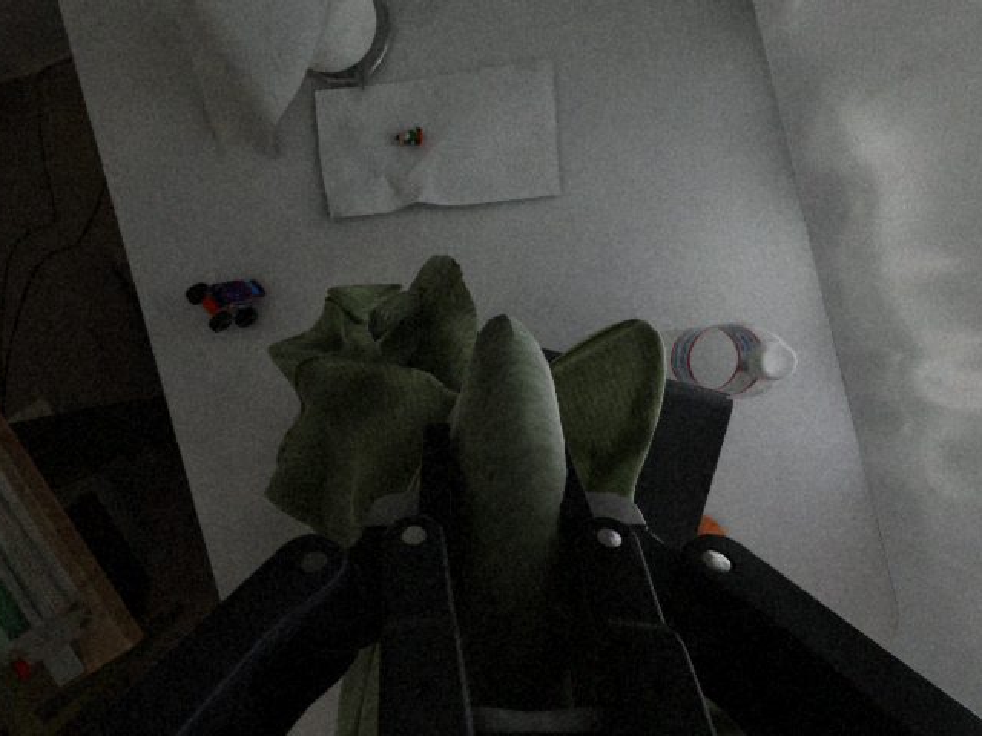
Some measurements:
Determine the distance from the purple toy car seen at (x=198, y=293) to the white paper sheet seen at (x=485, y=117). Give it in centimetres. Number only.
38.1

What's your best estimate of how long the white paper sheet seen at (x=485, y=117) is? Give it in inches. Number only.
10.9

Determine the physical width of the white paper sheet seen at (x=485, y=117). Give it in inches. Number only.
6.0

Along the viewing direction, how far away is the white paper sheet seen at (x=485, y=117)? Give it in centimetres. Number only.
52.7

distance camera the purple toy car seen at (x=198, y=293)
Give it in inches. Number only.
19.5

